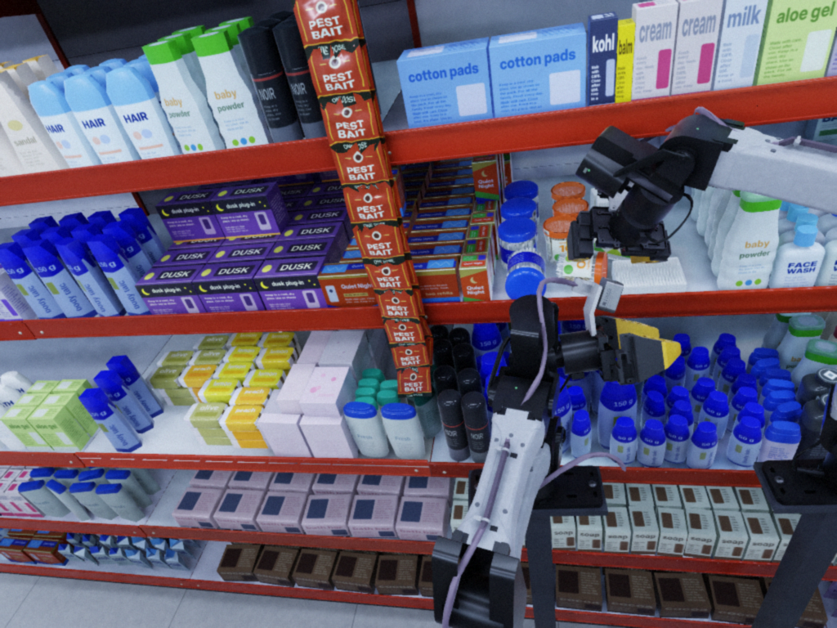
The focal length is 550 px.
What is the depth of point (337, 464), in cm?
117.5
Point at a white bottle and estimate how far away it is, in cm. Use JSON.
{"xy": [398, 425], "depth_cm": 108.0}
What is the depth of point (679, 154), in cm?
60.3
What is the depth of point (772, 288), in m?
0.877
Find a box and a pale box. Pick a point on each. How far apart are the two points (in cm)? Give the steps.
Box: at (542, 72), depth ~ 72.3 cm
Pale box: at (344, 355), depth ~ 118.5 cm
Gap across the image ~ 52.1 cm
Depth gap = 118.5 - 72.3 = 46.2 cm
Total distance = sqrt(gap across the image**2 + depth gap**2) = sqrt(52.1**2 + 46.2**2) = 69.6 cm
